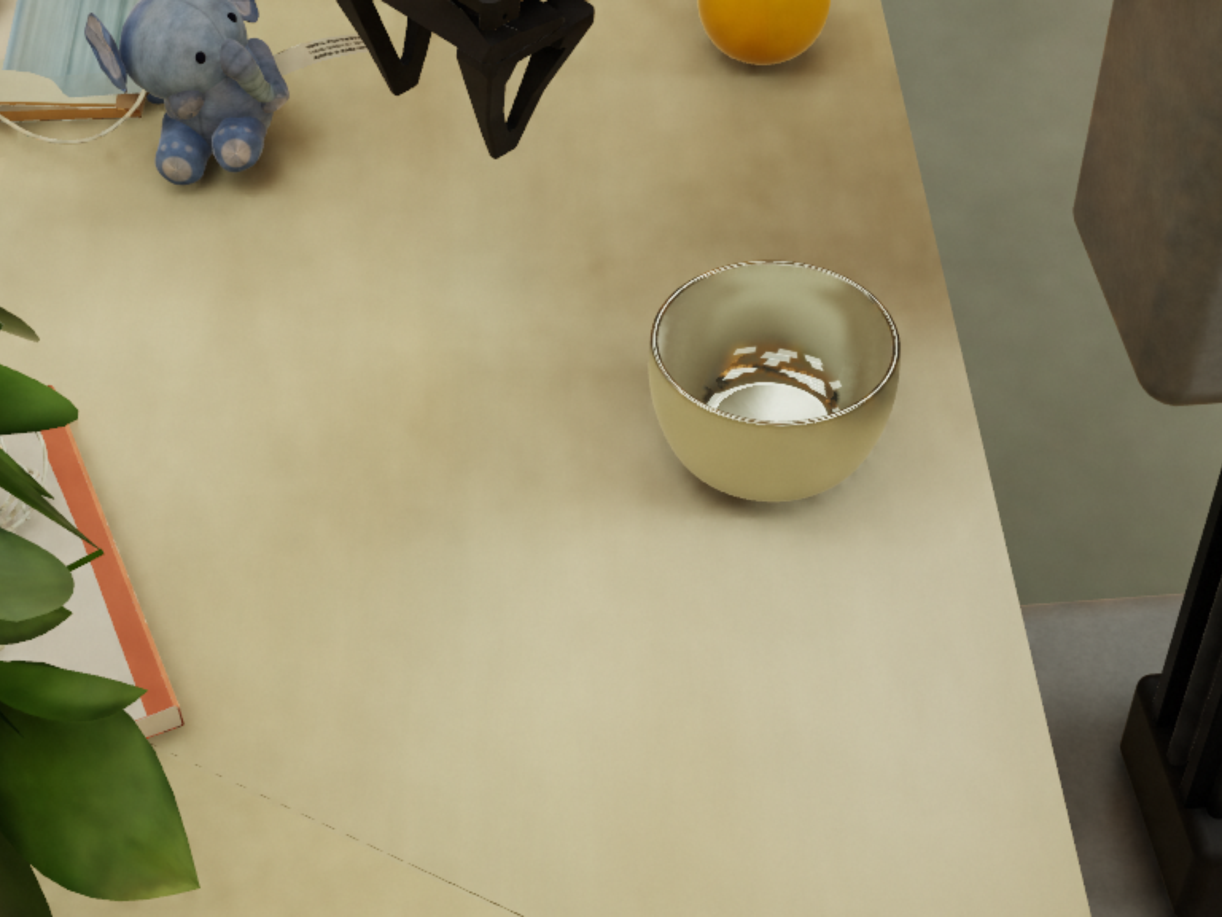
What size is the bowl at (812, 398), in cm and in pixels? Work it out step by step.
Actual size ≈ 10.8 cm
Edge pixels: (649, 380), (898, 380)
Apparent size = 898 − 649 = 249 px
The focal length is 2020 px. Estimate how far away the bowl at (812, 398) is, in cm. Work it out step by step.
Depth = focal length × actual size / apparent size = 2020 × 10.8 / 249 = 87.6 cm
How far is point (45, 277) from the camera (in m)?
1.034
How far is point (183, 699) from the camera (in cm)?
84.0
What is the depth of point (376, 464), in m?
0.935
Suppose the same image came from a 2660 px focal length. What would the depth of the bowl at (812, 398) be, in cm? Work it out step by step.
Depth = focal length × actual size / apparent size = 2660 × 10.8 / 249 = 115.4 cm
